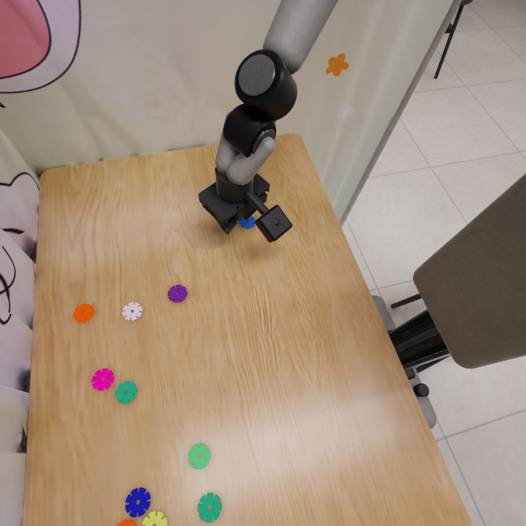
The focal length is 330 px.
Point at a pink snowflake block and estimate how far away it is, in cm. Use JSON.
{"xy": [100, 377], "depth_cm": 50.7}
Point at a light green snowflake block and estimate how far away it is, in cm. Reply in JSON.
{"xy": [194, 459], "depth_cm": 46.7}
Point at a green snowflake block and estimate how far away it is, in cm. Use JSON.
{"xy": [133, 385], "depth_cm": 50.5}
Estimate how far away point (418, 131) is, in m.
1.921
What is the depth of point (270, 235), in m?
0.483
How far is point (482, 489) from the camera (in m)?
1.121
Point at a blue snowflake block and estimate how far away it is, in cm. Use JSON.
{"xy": [133, 501], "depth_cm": 44.0}
